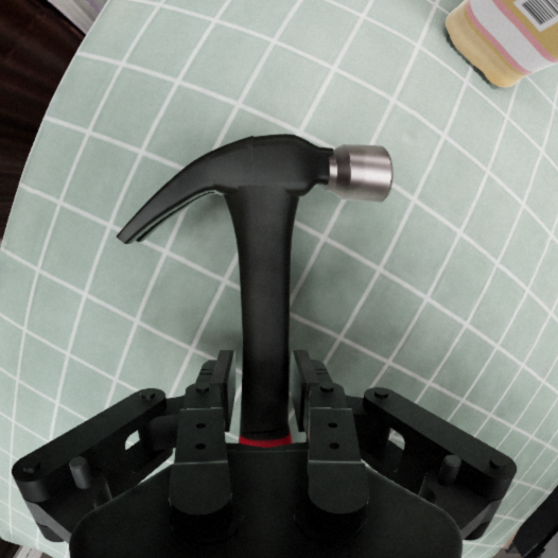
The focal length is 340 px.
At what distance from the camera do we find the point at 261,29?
16.3 cm

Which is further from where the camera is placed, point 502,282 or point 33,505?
point 502,282

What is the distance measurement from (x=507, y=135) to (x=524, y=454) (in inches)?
10.87

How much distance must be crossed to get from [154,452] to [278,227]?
9.4 cm

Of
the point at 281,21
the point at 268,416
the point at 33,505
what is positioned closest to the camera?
the point at 33,505

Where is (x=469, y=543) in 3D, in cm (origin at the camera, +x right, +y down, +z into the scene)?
(22.8, 28.8, 25.7)

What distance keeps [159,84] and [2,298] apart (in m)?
0.18

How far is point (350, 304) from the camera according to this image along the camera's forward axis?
0.20m

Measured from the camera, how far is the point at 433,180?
0.19 meters

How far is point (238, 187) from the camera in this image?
0.402 feet

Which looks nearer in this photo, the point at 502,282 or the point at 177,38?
the point at 177,38

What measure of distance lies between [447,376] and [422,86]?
0.19m

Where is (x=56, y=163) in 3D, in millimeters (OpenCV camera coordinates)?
(-134, -75, 169)

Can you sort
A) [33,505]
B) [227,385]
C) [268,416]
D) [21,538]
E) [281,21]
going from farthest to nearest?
[21,538] → [281,21] → [268,416] → [227,385] → [33,505]

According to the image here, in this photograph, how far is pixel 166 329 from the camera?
19.2 cm

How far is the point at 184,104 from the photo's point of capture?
170 millimetres

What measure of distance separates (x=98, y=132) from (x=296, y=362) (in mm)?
170

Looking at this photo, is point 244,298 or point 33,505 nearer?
point 33,505

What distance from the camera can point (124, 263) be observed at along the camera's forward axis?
185 millimetres

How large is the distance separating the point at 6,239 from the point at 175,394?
6.20 inches

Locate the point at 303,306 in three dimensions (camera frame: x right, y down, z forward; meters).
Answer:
(0.014, 0.015, 0.192)

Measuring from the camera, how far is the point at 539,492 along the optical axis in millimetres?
249

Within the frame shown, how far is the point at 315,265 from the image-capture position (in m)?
0.19
